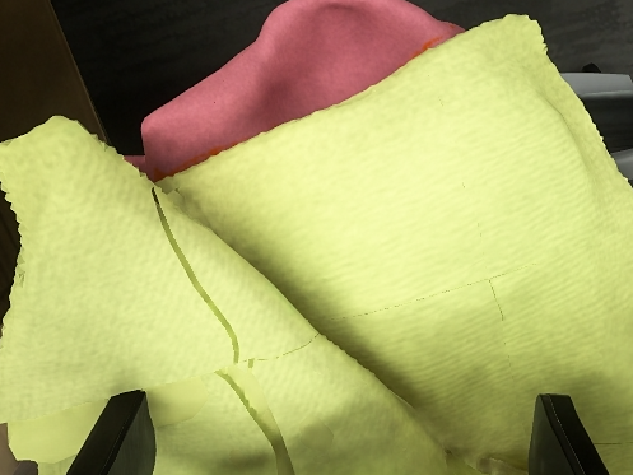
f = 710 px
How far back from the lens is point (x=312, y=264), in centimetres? 16 centimetres
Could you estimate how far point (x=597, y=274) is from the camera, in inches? 7 inches
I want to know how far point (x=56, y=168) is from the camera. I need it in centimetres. 13 centimetres
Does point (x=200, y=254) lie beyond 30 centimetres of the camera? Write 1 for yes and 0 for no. 0
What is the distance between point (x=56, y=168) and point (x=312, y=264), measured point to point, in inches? 2 inches
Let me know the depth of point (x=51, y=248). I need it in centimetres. 13 centimetres
